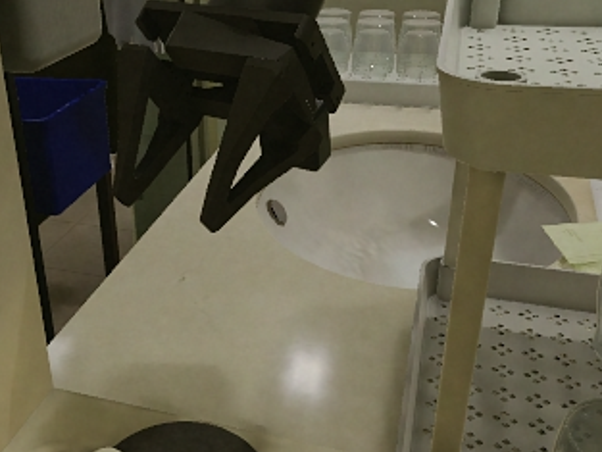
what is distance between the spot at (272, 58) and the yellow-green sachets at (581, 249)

That's roughly 502 millimetres.

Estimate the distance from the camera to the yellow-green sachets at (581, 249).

About 720 millimetres.

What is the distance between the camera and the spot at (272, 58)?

313 millimetres or so.

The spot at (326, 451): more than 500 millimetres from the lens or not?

No.

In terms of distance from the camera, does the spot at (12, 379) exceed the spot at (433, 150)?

No.

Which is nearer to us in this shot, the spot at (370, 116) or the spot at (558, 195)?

The spot at (558, 195) is closest.

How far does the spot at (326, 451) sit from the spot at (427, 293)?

They're about 296 millimetres apart.

